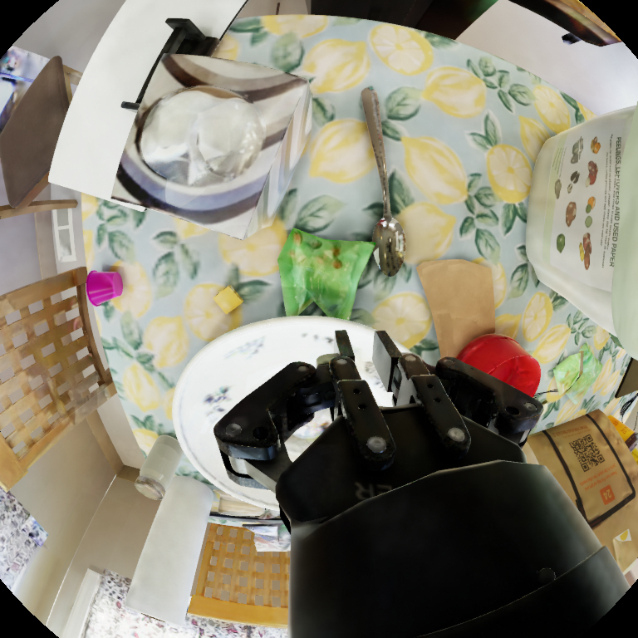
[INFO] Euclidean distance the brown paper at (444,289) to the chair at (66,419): 86.9 cm.
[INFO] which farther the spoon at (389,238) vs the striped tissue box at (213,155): The spoon.
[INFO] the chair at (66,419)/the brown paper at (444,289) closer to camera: The brown paper.
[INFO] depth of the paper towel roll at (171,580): 25.0 cm.
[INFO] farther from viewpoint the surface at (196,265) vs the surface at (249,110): The surface at (196,265).
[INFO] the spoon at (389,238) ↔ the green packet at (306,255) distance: 9.0 cm.
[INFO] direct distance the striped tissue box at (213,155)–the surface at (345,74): 20.9 cm.
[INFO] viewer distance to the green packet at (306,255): 28.6 cm.
